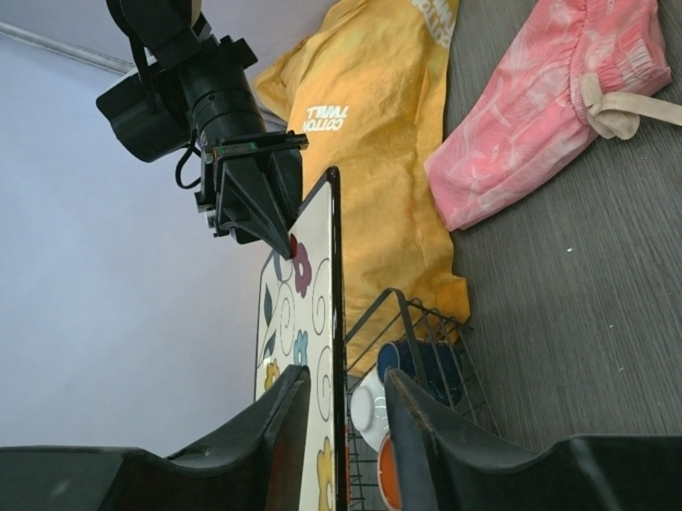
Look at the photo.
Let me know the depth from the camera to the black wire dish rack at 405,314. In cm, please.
39.9 cm
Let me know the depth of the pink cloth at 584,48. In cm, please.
34.4 cm
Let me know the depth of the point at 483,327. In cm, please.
44.9 cm
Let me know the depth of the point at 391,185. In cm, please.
56.2 cm
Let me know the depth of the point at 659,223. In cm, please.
30.2 cm
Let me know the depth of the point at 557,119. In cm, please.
36.2 cm
